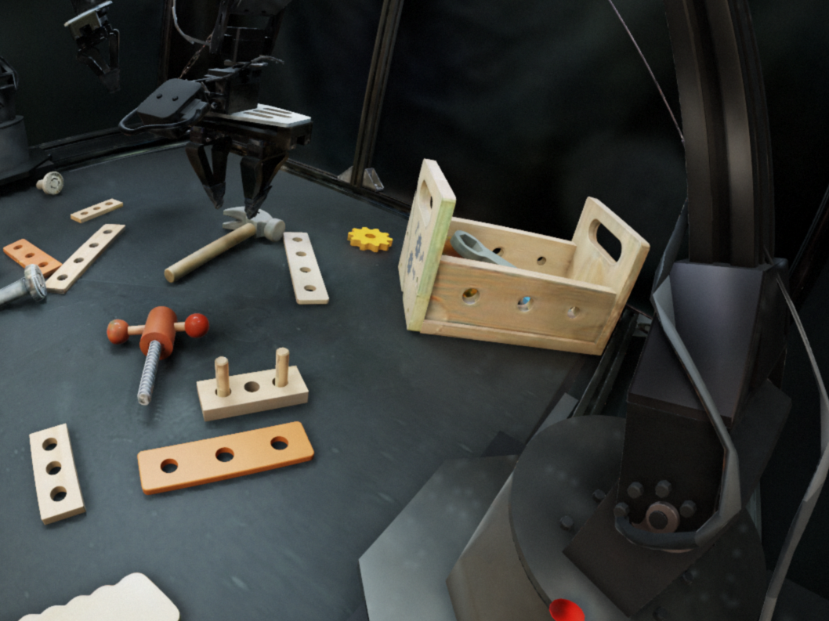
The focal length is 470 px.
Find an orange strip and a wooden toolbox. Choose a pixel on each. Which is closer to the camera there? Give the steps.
Orange strip: at (256, 442), depth ≈ 28.2 cm
Wooden toolbox: at (596, 272), depth ≈ 46.2 cm
Comparison: 28.2 < 46.2
Answer: orange strip
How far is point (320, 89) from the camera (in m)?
0.662
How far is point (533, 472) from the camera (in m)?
0.172
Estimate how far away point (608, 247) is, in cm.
53.7
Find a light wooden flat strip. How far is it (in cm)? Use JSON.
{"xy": [300, 279], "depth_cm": 45.1}
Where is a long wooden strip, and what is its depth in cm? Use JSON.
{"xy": [66, 272], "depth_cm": 38.1}
